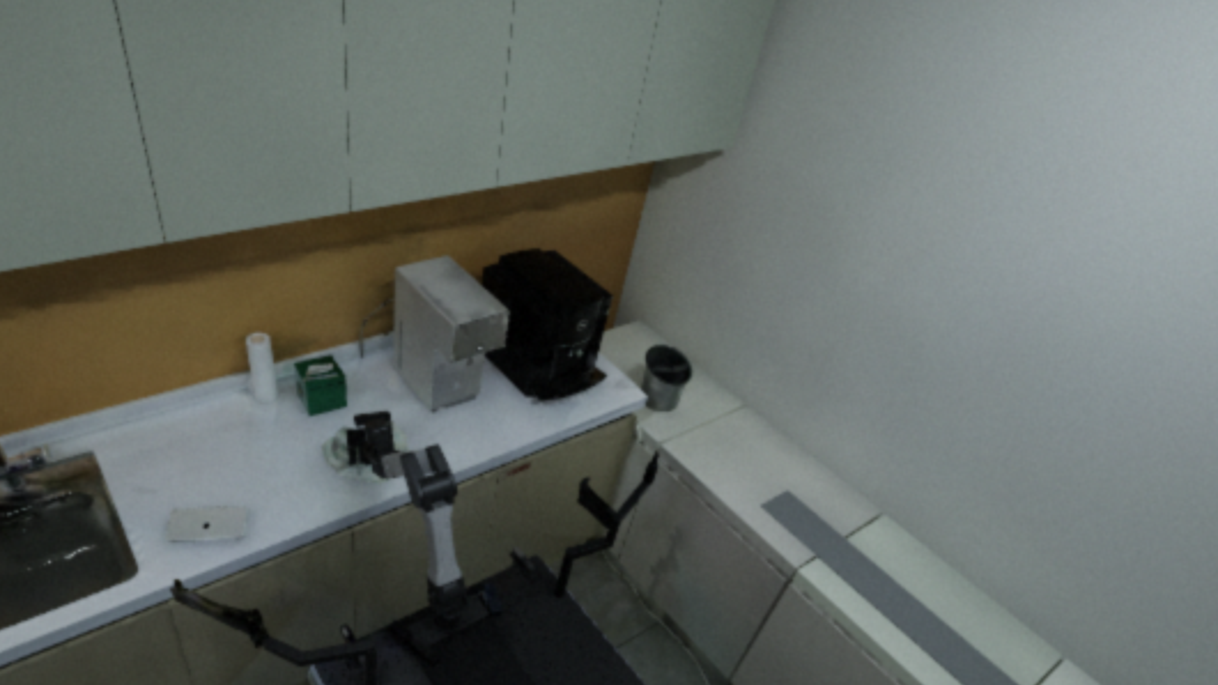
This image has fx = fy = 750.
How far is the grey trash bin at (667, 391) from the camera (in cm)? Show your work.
True span: about 23.1 cm
Edge pixels: (661, 410), (671, 347)
Apparent span = sqrt((671 - 661)^2 + (410 - 347)^2) = 64 px
Depth = focal length * true span / apparent span = 750 * 23.1 / 64 = 270.7 cm
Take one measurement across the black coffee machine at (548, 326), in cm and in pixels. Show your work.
True span: about 48.9 cm
Edge pixels: (546, 250), (551, 399)
Apparent span = sqrt((551 - 546)^2 + (399 - 250)^2) = 149 px
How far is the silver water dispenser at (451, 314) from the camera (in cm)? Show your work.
True span: about 43.6 cm
Edge pixels: (448, 406), (453, 259)
Apparent span = sqrt((453 - 448)^2 + (406 - 259)^2) = 147 px
Depth = focal length * true span / apparent span = 750 * 43.6 / 147 = 222.4 cm
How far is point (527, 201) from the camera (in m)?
2.489
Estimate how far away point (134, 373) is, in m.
2.028
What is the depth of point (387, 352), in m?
2.466
